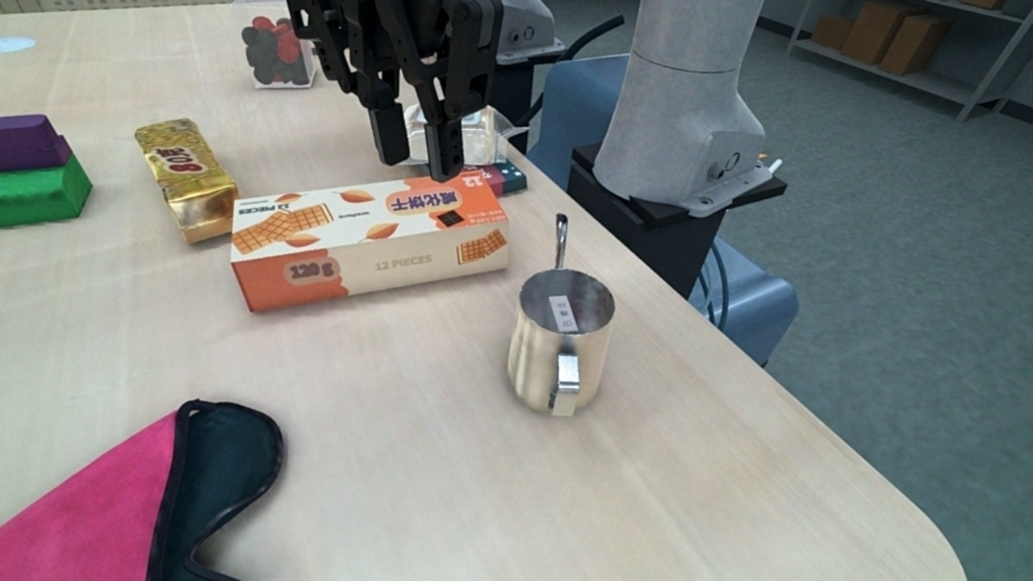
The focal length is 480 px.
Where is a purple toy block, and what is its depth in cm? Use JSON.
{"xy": [27, 135], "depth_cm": 43.7}
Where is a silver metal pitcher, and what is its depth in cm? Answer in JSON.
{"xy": [549, 383], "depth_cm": 31.9}
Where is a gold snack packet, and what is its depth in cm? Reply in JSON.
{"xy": [186, 191], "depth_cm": 43.1}
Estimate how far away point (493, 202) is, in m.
0.434
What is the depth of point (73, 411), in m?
0.319
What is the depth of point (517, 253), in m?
0.473
